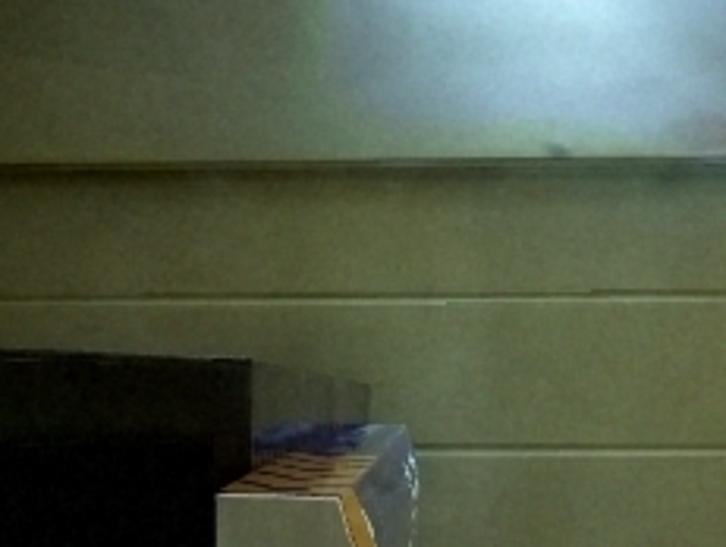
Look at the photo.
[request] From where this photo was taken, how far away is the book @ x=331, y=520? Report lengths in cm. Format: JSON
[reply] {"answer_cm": 18.2}
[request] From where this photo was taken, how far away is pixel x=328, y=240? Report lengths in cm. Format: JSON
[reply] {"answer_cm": 52.5}
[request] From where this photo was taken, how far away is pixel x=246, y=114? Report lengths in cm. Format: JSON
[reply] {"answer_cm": 52.4}
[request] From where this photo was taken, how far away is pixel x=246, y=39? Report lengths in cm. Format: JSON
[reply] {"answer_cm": 53.0}
